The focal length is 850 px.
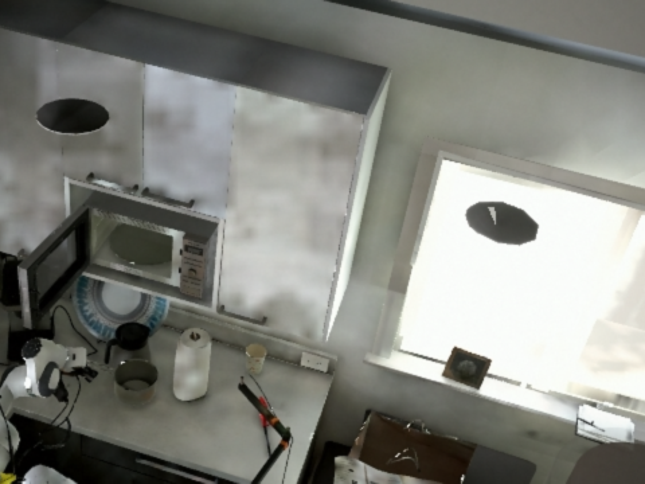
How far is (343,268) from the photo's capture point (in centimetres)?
294.2

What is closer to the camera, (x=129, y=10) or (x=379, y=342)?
(x=129, y=10)

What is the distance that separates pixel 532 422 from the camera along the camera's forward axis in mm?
3517

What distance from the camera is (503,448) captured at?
364.0 centimetres

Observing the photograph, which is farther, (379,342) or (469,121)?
(379,342)

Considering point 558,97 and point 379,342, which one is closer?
point 558,97

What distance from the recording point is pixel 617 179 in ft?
9.258

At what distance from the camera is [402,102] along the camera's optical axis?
2.856m

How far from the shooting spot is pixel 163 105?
2.643 metres

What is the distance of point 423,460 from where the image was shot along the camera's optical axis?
344.8 centimetres

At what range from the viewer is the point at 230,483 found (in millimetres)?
3205

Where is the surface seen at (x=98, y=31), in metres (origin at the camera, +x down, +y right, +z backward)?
(-0.670, -0.713, -2.707)

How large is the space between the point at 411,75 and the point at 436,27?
18.3 centimetres

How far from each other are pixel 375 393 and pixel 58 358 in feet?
4.785

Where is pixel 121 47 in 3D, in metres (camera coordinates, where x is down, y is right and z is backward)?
(-0.603, -0.624, -2.639)

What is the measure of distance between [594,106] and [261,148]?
105.9cm

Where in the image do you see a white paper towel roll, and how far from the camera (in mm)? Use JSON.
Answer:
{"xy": [196, 370], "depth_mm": 3288}

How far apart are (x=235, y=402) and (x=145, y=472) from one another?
0.436 meters
